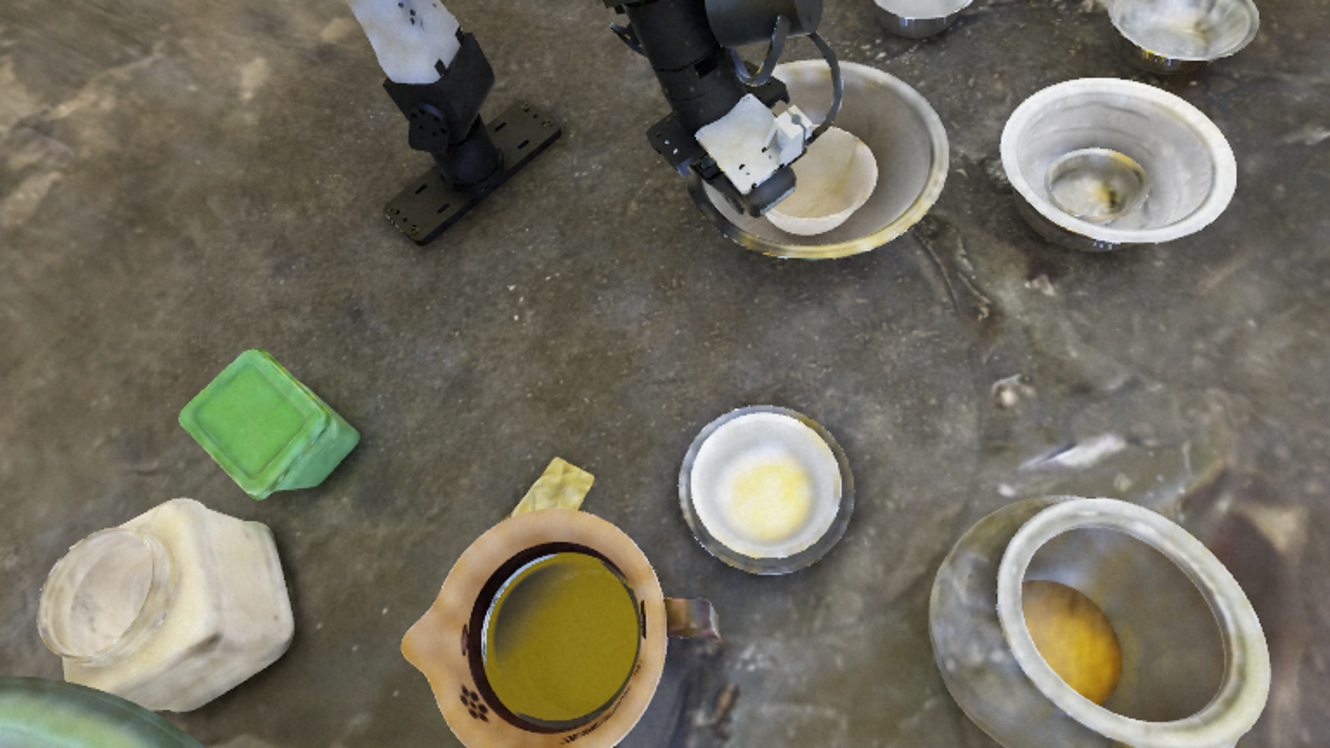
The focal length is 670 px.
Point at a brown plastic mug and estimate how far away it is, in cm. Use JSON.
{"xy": [527, 655], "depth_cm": 42.8}
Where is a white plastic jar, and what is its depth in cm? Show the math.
Pixel: (118, 601)
Edges: (129, 521), (207, 702)
Span in the image = sqrt((207 - 129)^2 + (702 - 521)^2) = 197 px
True span: about 14.9 cm
Distance = focal length * true span / span in the image = 670 * 14.9 / 197 = 50.7 cm
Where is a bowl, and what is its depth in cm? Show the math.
Pixel: (778, 494)
Edges: (691, 486), (841, 486)
Span in the image = 841 - 691 = 150 px
True span: about 10.9 cm
Distance = focal length * true span / span in the image = 670 * 10.9 / 150 = 48.7 cm
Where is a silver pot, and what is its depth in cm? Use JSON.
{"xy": [1129, 644], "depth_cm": 44.9}
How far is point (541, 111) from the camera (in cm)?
72.7
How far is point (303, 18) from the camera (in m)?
0.87
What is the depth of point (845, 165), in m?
0.63
